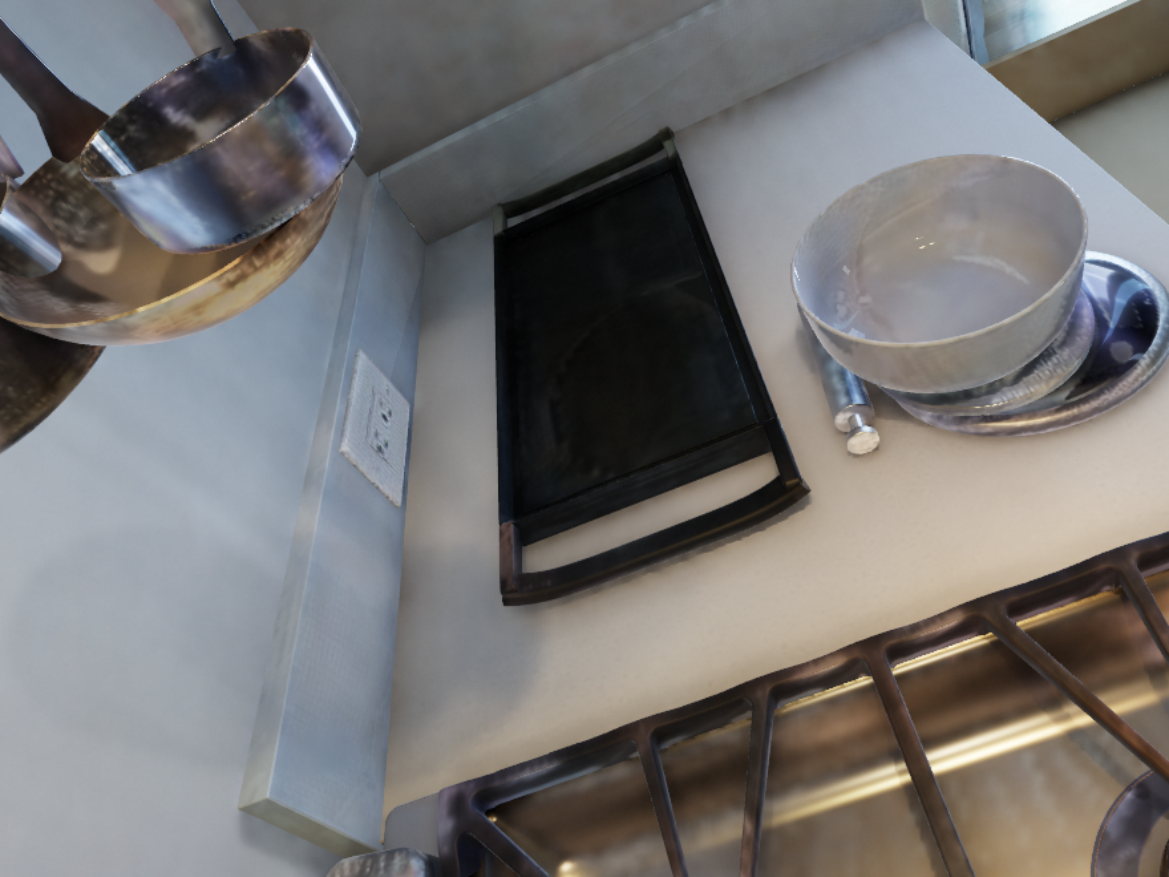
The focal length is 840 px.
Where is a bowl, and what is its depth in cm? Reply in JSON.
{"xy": [954, 275], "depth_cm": 59.2}
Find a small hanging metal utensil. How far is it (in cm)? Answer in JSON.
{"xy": [195, 150], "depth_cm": 14.7}
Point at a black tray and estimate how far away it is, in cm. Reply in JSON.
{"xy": [610, 322], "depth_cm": 73.6}
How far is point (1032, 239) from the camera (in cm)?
56.1
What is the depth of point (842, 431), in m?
0.581
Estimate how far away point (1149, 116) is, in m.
0.950
